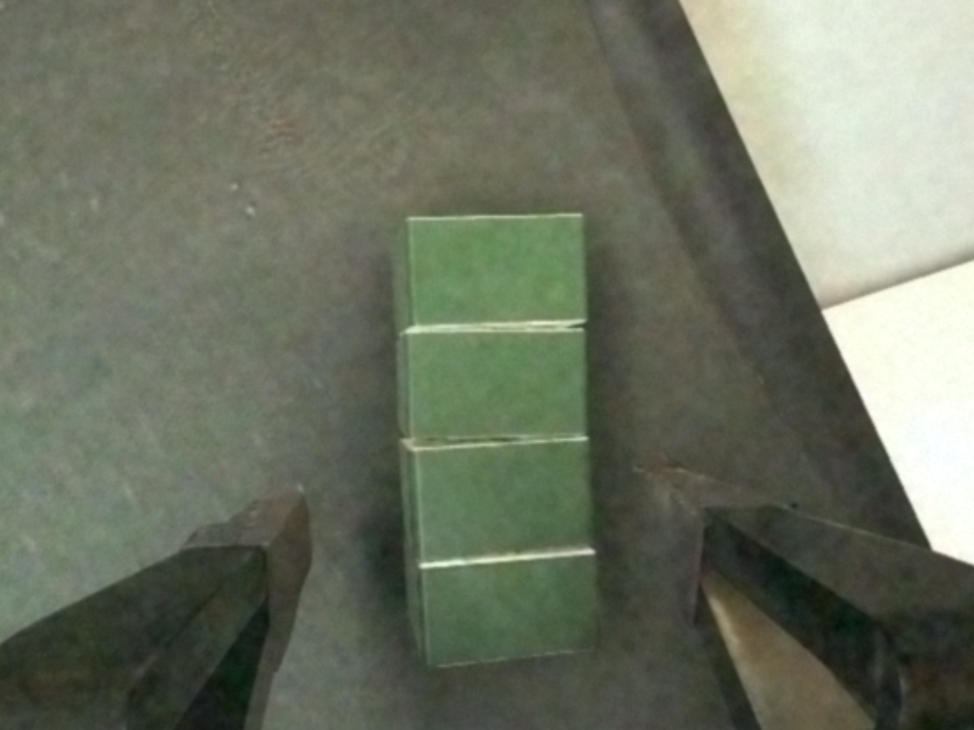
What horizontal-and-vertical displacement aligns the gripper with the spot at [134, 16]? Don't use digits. seven centimetres left, eight centimetres up
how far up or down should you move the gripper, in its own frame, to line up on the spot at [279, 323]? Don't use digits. two centimetres up
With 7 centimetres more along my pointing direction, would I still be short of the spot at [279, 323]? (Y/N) N
